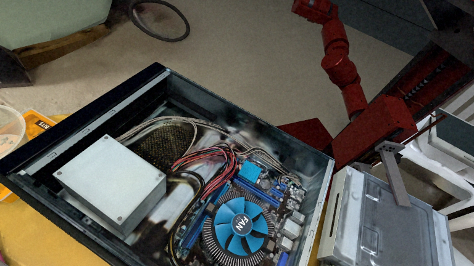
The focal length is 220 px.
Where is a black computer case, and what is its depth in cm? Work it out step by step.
Location: (91, 194)
Edge pixels: (59, 122), (309, 259)
Size in pixels = sqrt((309 - 59)**2 + (259 - 122)**2) = 285 px
Actual size ~ 37.5 cm
Depth = focal length * actual size / size in pixels = 220 * 37.5 / 285 = 28.9 cm
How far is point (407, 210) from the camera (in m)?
0.330
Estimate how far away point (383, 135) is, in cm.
36.8
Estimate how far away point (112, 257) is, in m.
0.224
